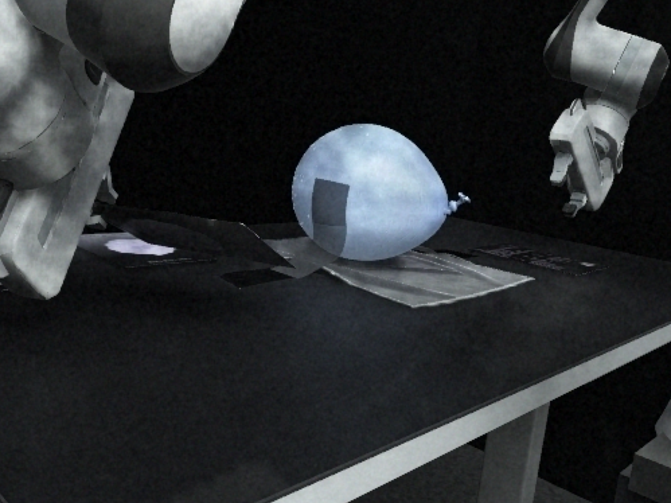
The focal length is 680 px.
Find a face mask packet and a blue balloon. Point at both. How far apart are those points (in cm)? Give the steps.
Face mask packet: at (549, 258), depth ≈ 105.6 cm
Blue balloon: at (387, 191), depth ≈ 80.9 cm
Gap in the image plane ≈ 31.4 cm
Depth gap = 105.6 − 80.9 = 24.7 cm
Distance = √(gap in the image plane² + depth gap²) = √(31.4² + 24.7²) = 40.0 cm
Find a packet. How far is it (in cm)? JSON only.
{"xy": [139, 226], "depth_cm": 61.8}
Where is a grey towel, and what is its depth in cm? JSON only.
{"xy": [421, 289], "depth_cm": 77.1}
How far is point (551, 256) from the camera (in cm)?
108.3
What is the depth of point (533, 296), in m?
0.820
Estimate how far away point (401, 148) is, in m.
0.836
